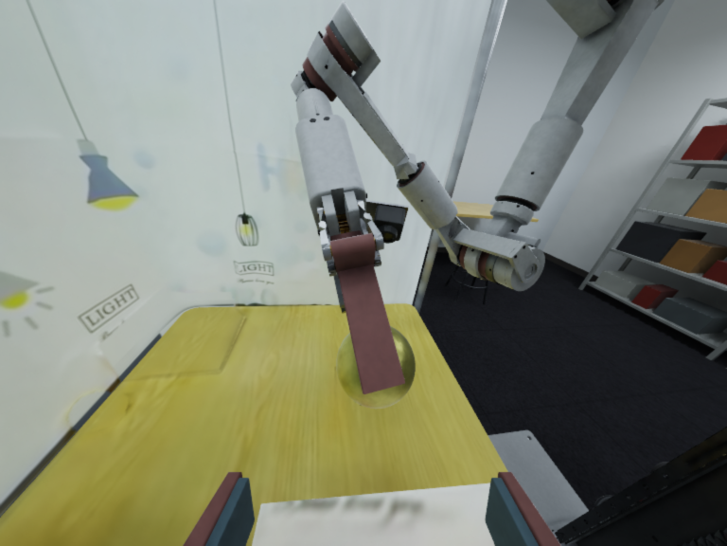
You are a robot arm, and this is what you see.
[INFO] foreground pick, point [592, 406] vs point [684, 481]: point [684, 481]
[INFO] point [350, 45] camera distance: 22.0 centimeters
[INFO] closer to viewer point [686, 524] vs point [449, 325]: point [686, 524]
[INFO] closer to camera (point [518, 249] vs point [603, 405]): point [518, 249]
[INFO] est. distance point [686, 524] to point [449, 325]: 144.1 centimeters
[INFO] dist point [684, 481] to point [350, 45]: 70.9 centimeters
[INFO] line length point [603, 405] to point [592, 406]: 8.0 centimeters
